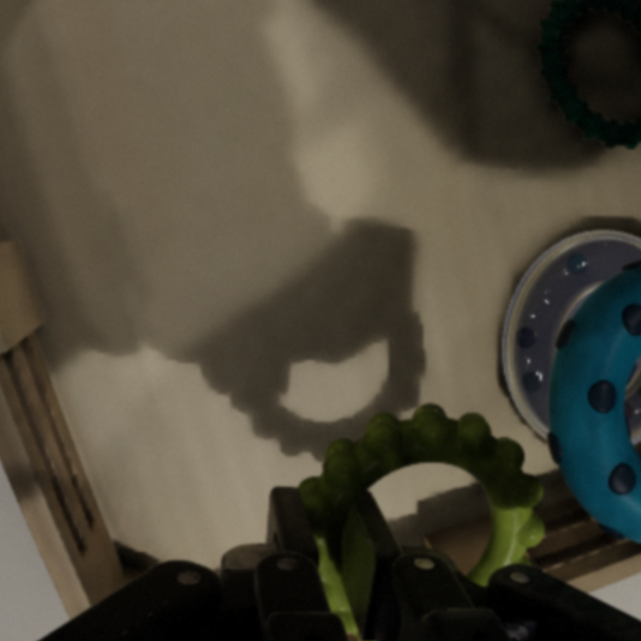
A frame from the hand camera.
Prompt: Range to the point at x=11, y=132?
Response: 20.5 cm.

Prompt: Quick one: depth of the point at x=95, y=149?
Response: 21.1 cm.

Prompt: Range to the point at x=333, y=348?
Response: 23.6 cm.

